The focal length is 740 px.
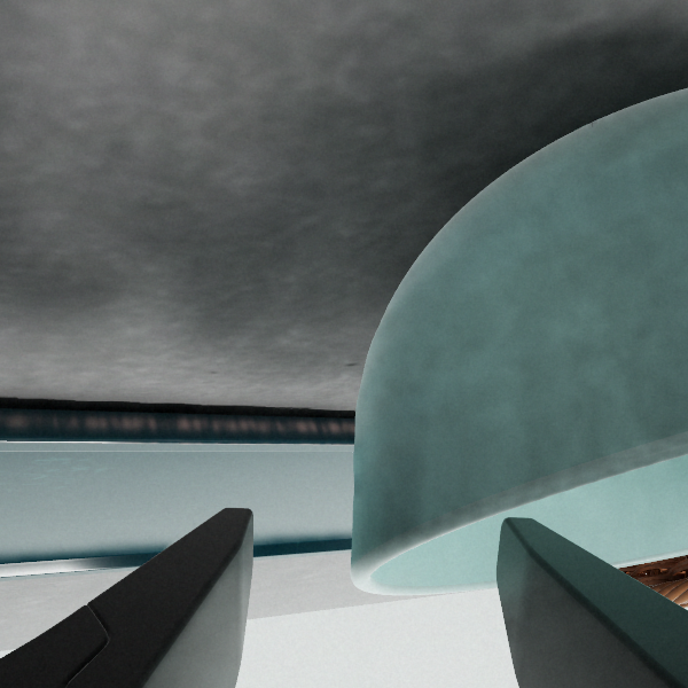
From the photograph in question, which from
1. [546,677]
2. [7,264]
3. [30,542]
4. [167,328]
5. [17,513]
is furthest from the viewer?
[30,542]

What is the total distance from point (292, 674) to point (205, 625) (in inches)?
28.79

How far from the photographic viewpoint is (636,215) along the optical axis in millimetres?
77

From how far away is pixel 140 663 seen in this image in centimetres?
6.2

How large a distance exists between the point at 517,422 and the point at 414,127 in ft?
0.178

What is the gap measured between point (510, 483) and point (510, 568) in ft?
0.108

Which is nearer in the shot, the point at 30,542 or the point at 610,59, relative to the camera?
the point at 610,59

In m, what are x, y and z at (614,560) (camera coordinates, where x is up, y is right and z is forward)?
(-0.048, 0.060, 0.164)

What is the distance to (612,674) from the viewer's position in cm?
7.2

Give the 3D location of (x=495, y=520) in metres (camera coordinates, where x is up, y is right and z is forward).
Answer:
(-0.038, 0.032, 0.159)

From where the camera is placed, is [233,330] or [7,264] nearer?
[7,264]

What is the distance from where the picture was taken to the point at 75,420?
0.569 ft

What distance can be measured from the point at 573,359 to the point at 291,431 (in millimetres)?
136

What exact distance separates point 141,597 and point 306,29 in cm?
6.8

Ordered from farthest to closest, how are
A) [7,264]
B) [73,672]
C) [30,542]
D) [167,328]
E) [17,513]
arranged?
1. [30,542]
2. [17,513]
3. [167,328]
4. [7,264]
5. [73,672]

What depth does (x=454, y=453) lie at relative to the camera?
0.081m

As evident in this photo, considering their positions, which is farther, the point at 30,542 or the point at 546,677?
the point at 30,542

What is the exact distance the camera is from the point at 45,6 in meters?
0.082

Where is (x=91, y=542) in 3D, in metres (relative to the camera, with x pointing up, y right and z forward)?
(-0.077, -0.098, 0.286)

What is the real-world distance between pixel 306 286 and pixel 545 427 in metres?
0.083

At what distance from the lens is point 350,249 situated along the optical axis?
13.9 cm

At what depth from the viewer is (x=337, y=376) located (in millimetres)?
194

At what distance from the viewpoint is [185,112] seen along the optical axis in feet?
0.328
